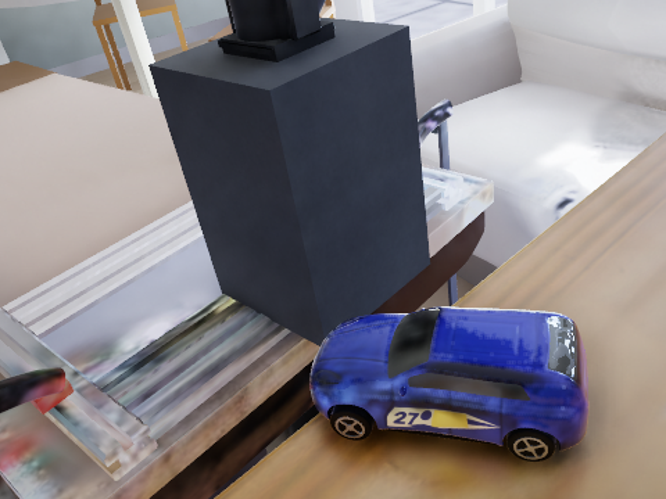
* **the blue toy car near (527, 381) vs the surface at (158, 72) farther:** the surface at (158, 72)
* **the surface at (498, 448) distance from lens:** 15 cm
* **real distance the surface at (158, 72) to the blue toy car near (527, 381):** 42 cm
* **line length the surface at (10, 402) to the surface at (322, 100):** 31 cm
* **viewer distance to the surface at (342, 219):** 48 cm
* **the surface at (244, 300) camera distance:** 58 cm
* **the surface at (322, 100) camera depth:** 43 cm
